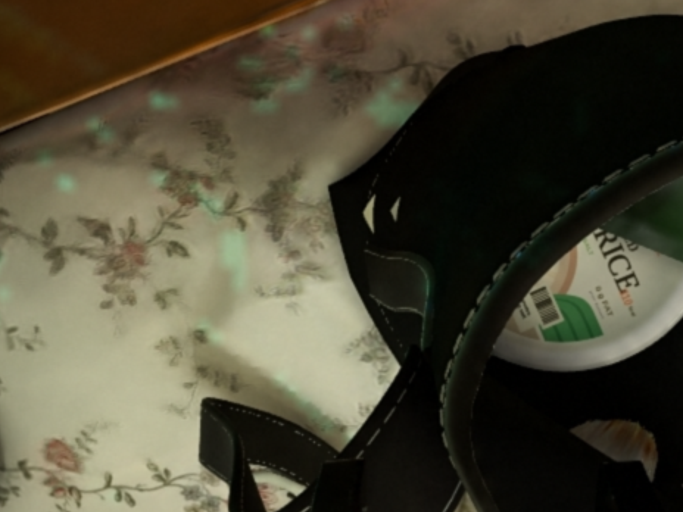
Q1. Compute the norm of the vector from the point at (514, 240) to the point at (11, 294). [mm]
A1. 406 mm

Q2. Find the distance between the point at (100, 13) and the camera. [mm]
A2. 329 mm

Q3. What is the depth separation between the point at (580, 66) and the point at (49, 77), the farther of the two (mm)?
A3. 71 mm

